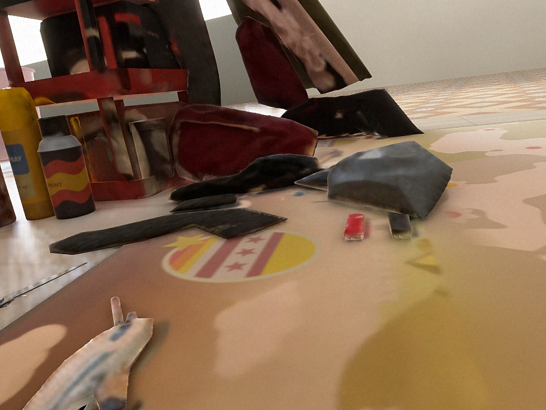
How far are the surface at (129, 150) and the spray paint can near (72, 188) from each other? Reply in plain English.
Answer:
It's about 136 mm.
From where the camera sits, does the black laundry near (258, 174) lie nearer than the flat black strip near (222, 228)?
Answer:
Nope
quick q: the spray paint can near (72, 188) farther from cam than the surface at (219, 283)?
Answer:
Yep
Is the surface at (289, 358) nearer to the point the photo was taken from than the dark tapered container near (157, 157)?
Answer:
Yep
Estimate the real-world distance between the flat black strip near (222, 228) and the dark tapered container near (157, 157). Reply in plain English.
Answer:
Approximately 303 mm.
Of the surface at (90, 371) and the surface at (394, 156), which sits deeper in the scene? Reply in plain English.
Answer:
Farther: the surface at (394, 156)
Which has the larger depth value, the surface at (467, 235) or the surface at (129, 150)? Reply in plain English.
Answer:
That's the surface at (129, 150).
